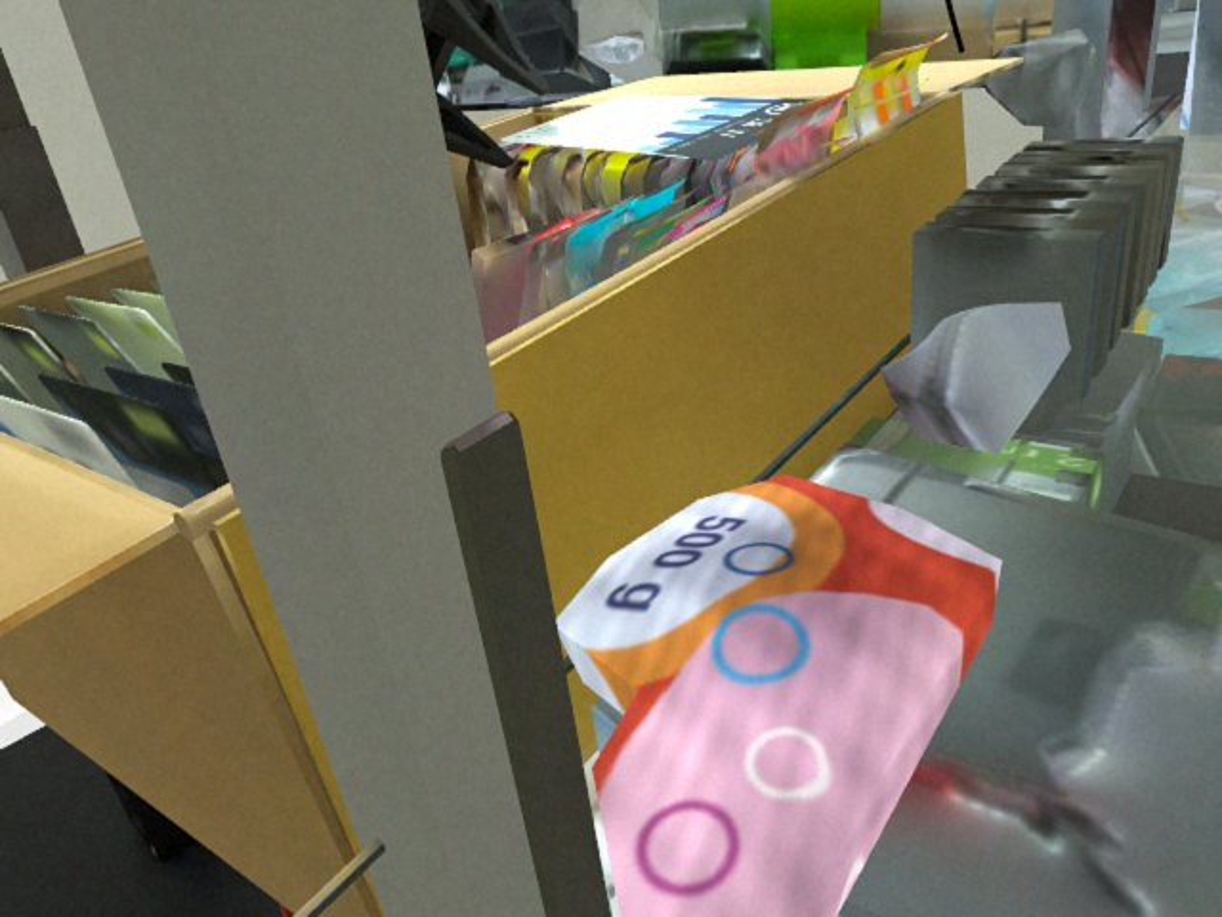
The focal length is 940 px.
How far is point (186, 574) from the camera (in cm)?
23.0
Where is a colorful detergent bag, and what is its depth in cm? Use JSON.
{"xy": [779, 801], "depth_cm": 14.4}
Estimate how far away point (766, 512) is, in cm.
21.3
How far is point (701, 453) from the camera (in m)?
0.357
